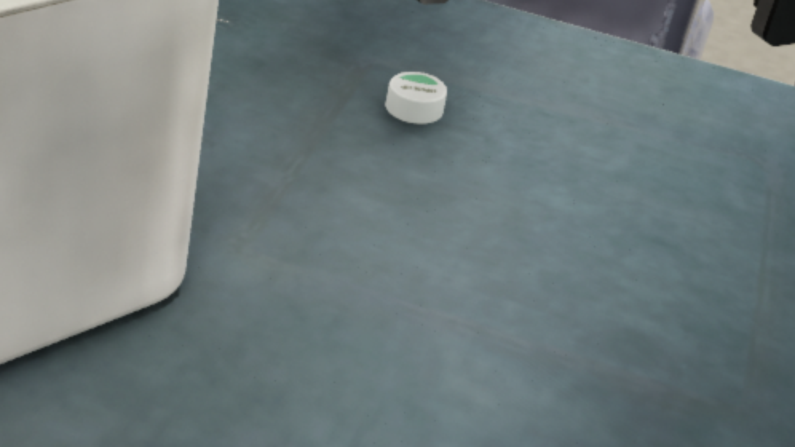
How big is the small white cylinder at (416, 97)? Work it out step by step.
True size ≈ 3.0 cm
Endpoints: (388, 92), (445, 103)
Apparent size = √((445 - 388)² + (103 - 92)²) = 58 px
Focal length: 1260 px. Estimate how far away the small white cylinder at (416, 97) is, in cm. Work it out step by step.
Distance from the camera = focal length · true size / apparent size = 1260 · 3.0 / 58 = 65.2 cm
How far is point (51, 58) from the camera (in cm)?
42.3
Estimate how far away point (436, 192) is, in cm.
61.3
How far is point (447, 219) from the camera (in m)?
0.60
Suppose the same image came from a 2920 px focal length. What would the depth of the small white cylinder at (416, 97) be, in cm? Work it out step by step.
Distance from the camera = focal length · true size / apparent size = 2920 · 3.0 / 58 = 151.0 cm
